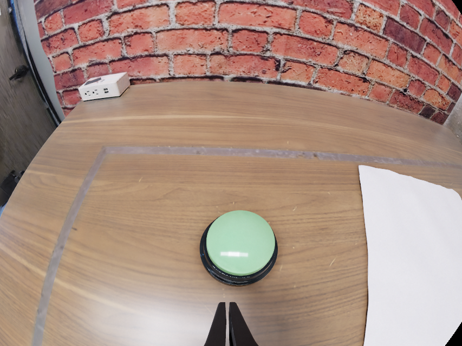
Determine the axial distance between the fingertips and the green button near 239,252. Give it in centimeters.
8.0
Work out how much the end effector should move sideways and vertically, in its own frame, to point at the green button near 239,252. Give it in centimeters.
1.5 right; 2.7 down
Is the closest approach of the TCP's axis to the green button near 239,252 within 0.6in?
No.
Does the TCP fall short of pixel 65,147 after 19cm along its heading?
Yes.
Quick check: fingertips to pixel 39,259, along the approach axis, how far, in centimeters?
7.4
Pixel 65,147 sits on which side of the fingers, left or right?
left
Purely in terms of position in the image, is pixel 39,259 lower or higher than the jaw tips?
Higher.
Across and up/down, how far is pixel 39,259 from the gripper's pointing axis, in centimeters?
26.7 left; 8.3 down
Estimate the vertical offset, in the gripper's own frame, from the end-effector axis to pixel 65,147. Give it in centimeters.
4.4 up
